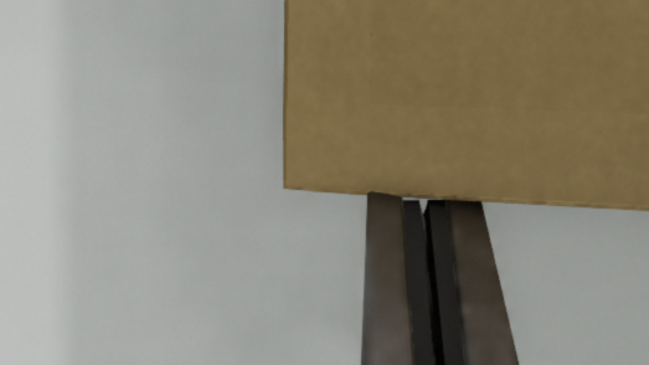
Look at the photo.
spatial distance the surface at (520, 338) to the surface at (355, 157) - 86 millimetres
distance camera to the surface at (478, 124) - 104 millimetres
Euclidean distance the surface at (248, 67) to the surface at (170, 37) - 16 millimetres
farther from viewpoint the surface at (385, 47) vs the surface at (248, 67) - The surface at (248, 67)
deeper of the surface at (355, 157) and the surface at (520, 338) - The surface at (520, 338)
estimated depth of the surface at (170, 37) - 173 millimetres
